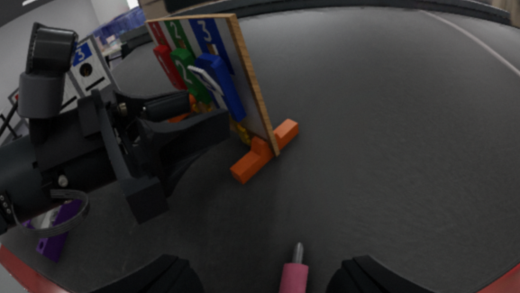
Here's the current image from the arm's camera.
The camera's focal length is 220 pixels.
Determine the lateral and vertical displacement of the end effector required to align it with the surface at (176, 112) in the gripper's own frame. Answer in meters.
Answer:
Left 0.086 m, up 0.083 m
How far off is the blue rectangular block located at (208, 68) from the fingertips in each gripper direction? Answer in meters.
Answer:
Left 0.051 m, up 0.118 m, forward 0.112 m
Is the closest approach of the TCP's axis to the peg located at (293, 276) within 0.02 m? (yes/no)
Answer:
No
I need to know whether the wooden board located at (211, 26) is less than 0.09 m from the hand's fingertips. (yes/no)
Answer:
No
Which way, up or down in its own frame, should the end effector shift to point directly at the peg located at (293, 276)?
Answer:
Down
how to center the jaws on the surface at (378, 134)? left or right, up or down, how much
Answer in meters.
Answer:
Right 0.136 m, up 0.065 m
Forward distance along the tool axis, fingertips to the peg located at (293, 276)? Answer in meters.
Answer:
Roughly 0.078 m
